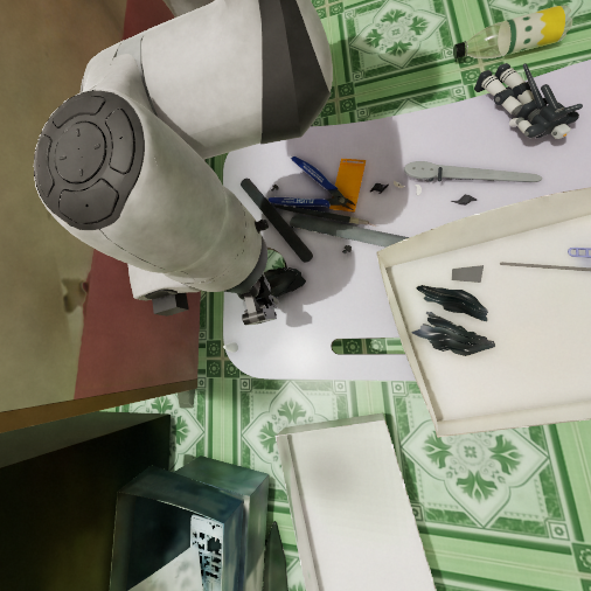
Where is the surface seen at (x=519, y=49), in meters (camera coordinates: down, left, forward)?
(-0.513, -0.451, 0.737)

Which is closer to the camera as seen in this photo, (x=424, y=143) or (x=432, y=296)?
(x=432, y=296)

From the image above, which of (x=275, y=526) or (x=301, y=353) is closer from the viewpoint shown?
(x=301, y=353)

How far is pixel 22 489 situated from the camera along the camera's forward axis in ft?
1.460

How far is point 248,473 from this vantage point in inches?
28.99

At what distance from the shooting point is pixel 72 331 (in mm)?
444

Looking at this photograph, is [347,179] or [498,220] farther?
[347,179]

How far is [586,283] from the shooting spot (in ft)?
1.505

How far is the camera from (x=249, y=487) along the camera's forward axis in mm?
675

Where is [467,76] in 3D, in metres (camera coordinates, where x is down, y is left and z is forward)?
(-0.489, -0.370, 0.778)

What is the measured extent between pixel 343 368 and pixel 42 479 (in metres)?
0.440

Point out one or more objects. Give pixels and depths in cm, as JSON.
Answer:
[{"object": "large white box lid", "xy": [567, 332], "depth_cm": 45.7}, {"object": "open blue box", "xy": [166, 561], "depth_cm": 61.0}, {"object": "empty white box lid", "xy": [331, 512], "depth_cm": 72.7}]

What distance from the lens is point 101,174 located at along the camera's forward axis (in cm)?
14.8

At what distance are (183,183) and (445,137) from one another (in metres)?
0.459

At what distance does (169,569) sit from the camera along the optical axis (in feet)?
1.885

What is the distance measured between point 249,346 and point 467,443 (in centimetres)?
43.4

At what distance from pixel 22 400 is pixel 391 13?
1095 millimetres

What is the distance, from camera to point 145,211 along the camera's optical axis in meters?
0.161
